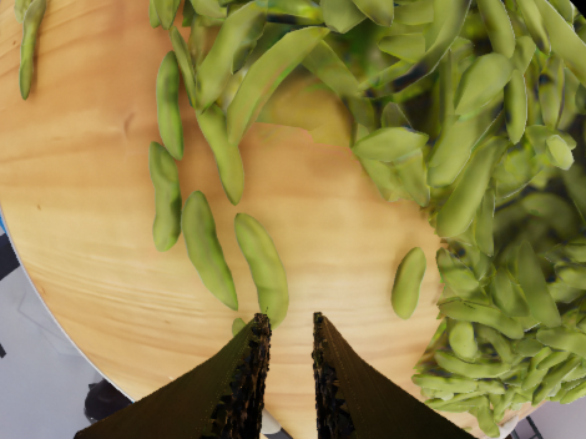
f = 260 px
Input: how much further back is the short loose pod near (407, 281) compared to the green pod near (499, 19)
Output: 2.7 in.
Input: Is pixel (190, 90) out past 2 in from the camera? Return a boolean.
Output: True
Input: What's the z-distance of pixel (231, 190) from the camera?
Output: 3.5 in.
